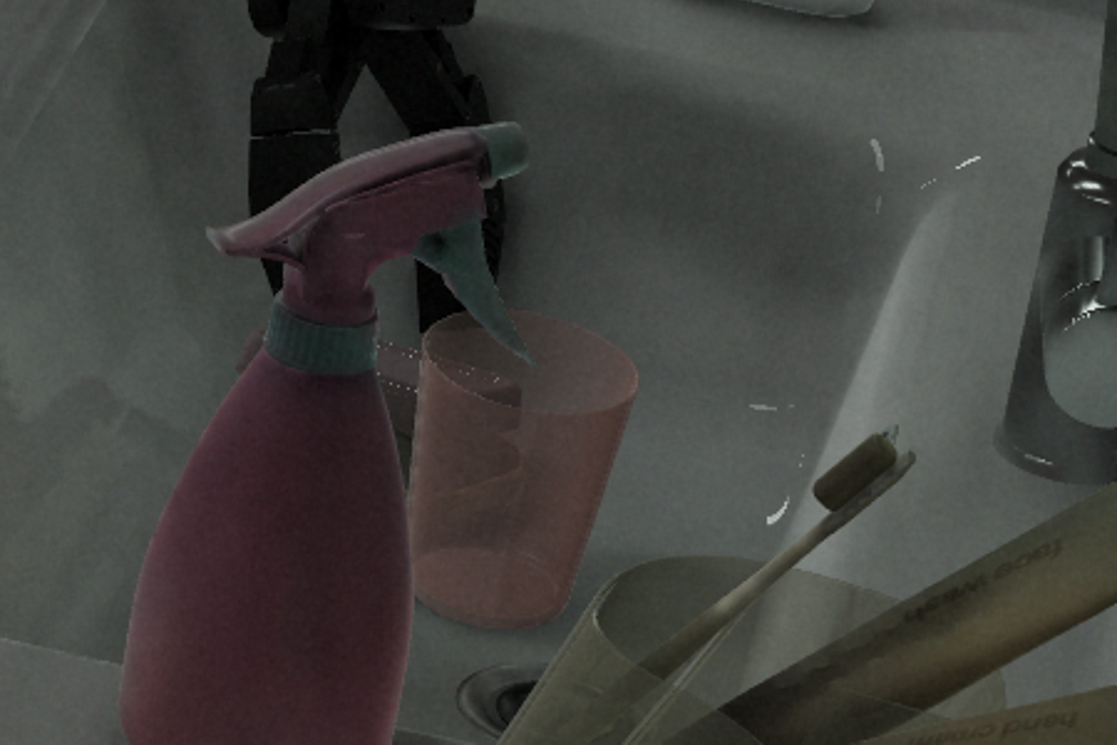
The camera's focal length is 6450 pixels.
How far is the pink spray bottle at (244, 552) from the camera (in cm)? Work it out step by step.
Actual size: about 7.7 cm
Endpoints: (151, 539), (413, 577)
Apparent size = sqrt((413 - 151)^2 + (577 - 539)^2) = 265 px
Depth = focal length * actual size / apparent size = 6450 * 7.7 / 265 = 187.4 cm
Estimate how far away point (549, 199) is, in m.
2.495
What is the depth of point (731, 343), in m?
2.484
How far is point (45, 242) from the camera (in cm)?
232.8
